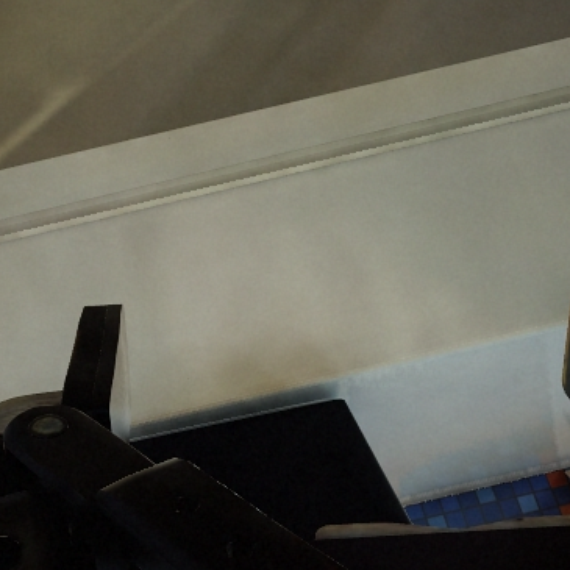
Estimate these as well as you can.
[INFO] range to pixel (x=288, y=269) from gripper tips: 3 inches
